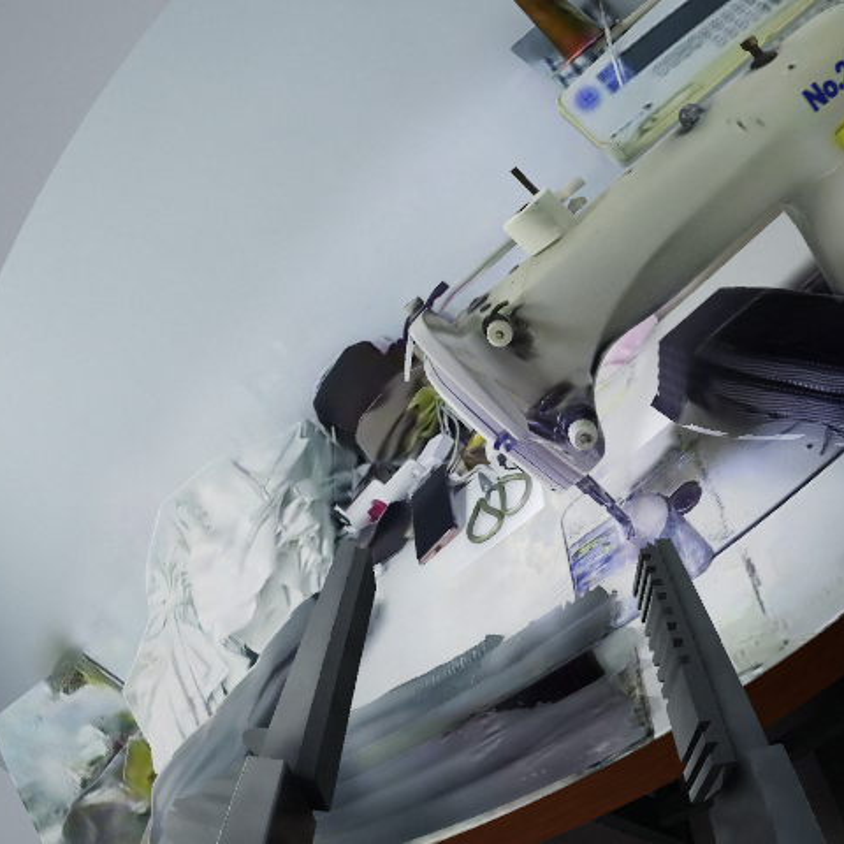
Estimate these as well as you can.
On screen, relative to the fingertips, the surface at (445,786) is lower.
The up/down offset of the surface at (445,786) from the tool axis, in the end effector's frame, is 349 millimetres down.
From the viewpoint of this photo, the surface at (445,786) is 394 millimetres away.
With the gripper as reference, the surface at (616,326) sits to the right.
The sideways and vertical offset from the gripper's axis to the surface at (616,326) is 82 millimetres right and 24 millimetres down.
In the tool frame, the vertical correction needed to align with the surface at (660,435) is 163 millimetres down.
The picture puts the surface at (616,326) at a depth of 371 millimetres.
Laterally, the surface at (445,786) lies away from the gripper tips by 35 millimetres left.
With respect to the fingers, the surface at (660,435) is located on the right.
